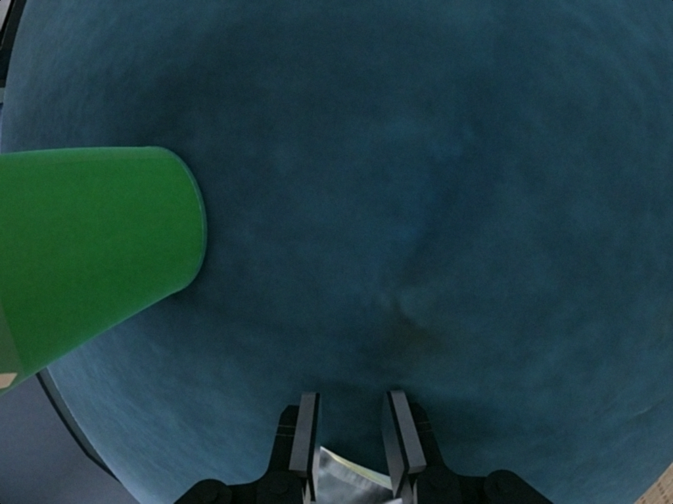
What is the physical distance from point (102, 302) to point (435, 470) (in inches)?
4.05

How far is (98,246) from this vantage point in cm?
5.7

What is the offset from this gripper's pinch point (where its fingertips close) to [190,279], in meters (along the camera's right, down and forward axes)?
(-0.066, -0.052, 0.013)

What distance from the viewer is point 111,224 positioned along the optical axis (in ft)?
0.202

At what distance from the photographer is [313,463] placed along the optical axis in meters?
0.067

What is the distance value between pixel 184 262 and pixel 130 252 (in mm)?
27

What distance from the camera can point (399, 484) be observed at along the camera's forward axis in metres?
0.067

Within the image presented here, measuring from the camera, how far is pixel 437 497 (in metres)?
0.052

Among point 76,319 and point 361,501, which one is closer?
point 76,319

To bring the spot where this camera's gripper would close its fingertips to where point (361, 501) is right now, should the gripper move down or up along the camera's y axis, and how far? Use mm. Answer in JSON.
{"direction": "down", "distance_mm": 49}

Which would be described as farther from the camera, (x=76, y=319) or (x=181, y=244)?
(x=181, y=244)

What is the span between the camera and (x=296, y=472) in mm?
64

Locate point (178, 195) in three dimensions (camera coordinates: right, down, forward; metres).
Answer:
(-0.055, -0.020, 0.089)

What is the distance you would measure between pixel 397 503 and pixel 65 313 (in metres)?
0.143

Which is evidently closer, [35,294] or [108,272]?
[35,294]

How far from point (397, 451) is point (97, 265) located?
0.101m

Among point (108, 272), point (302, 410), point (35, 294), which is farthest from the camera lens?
point (302, 410)

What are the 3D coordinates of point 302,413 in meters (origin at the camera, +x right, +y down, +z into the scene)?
(-0.011, 0.054, 0.086)

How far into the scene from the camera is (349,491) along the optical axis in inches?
3.94

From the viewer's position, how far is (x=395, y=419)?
0.273 feet

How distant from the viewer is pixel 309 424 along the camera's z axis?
0.268 feet

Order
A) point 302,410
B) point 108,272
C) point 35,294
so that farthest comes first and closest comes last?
point 302,410, point 108,272, point 35,294

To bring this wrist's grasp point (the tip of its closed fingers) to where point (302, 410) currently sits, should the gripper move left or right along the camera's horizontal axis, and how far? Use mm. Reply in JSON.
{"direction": "left", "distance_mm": 18}

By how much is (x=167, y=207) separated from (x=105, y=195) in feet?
0.079

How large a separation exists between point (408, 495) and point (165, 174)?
128mm

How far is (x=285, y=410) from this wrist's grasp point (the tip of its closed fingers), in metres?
0.025

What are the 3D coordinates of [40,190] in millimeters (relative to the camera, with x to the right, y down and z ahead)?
(-70, -15, 42)
